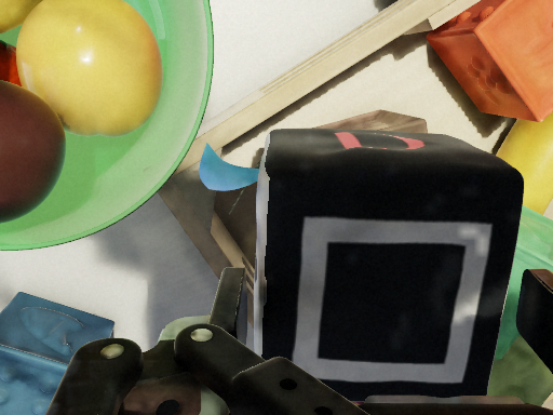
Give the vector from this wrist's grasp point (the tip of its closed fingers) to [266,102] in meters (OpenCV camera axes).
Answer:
(-0.038, -0.069, 0.042)

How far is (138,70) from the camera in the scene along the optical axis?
0.677 ft

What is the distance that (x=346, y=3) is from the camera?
0.850 ft

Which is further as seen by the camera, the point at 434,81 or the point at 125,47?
the point at 434,81

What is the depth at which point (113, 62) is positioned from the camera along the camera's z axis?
19.8cm

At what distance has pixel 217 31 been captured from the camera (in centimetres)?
25.5

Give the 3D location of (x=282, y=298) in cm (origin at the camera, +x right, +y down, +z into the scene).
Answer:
(0.2, 2.7, 15.2)

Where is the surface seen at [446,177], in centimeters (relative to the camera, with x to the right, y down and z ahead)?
(4.8, -0.8, 14.4)

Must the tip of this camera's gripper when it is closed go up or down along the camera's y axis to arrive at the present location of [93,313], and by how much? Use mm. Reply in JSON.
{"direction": "down", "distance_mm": 36}

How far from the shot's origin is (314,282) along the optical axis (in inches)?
5.87

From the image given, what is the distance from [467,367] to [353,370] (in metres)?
0.037

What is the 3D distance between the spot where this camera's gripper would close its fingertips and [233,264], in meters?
0.085

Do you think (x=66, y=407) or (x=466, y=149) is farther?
(x=466, y=149)

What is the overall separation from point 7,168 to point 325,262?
11.4cm

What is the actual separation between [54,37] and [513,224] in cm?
17.3

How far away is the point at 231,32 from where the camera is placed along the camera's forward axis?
10.09 inches

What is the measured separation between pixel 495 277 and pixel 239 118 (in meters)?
0.118

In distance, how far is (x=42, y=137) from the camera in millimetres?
183

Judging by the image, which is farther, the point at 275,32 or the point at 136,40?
the point at 275,32

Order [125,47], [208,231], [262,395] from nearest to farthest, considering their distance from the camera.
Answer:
[262,395] < [125,47] < [208,231]

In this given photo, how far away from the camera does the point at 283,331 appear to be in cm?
15.7

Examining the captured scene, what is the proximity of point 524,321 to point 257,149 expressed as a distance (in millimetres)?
158

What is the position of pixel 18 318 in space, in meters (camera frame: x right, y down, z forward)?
(-0.131, 0.056, 0.259)

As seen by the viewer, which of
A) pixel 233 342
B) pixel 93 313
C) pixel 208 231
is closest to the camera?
pixel 233 342

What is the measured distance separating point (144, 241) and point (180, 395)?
0.583ft

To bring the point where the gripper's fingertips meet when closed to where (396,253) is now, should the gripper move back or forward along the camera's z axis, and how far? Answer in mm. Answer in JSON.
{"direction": "back", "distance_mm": 25}

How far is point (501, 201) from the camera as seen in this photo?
0.480 ft
